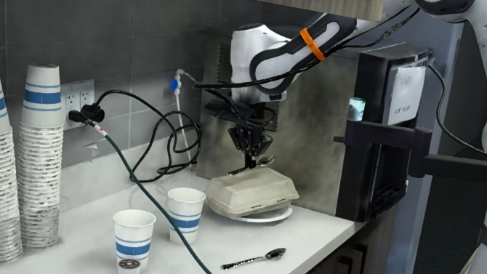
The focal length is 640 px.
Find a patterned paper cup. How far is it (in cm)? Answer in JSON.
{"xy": [129, 222], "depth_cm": 137.6}
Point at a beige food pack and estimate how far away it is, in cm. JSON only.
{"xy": [281, 190], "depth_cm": 167.4}
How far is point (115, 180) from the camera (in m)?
1.759
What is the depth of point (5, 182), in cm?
127.8
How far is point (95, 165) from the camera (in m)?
1.676
